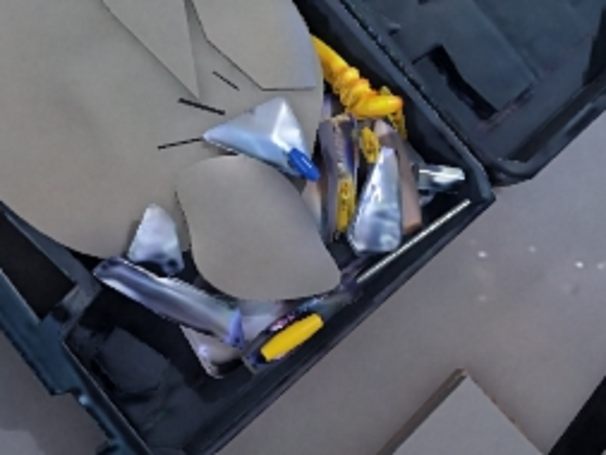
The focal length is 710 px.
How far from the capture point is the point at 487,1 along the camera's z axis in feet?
1.87

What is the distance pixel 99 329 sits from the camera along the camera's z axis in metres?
0.45

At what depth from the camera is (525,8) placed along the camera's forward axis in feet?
1.90

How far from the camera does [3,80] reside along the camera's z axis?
1.357ft

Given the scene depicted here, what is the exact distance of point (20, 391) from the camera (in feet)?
1.43

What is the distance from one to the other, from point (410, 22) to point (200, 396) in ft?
0.99

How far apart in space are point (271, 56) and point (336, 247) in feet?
0.43

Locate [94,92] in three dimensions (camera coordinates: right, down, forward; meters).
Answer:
(-0.131, -0.085, 0.430)

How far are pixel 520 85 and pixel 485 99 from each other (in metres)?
0.03

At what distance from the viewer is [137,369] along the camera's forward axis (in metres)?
0.44

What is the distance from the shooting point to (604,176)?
58.8 centimetres

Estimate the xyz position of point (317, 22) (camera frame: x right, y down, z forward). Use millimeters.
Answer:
(8, -145, 510)

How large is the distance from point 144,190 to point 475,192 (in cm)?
22.0

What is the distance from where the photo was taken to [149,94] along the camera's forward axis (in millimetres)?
441
